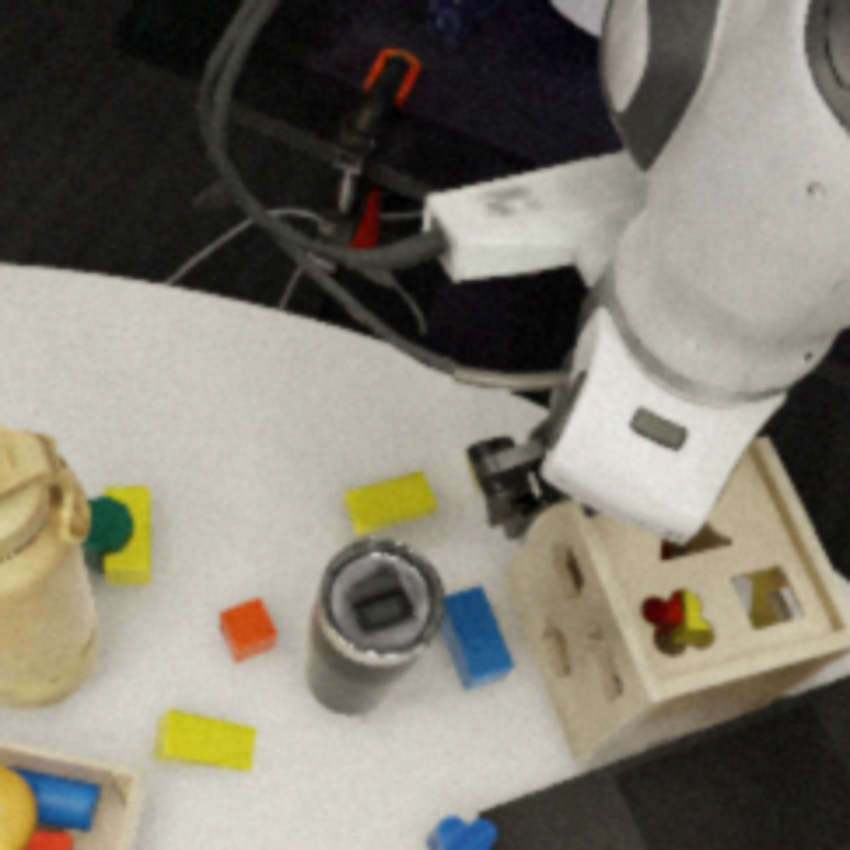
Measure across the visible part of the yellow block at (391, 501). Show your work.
True size ≈ 6.0 cm
Opposite edges: (349, 514), (429, 491)
Size in pixels = sqrt((429 - 349)^2 + (514 - 491)^2) = 83 px
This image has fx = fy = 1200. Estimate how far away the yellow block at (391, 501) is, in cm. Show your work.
Distance = focal length * true size / size in pixels = 1200 * 6.0 / 83 = 86.7 cm
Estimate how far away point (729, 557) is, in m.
0.715
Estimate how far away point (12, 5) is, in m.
1.916
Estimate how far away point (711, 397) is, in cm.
44.5
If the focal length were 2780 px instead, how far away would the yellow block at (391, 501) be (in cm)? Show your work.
Distance = focal length * true size / size in pixels = 2780 * 6.0 / 83 = 201.0 cm
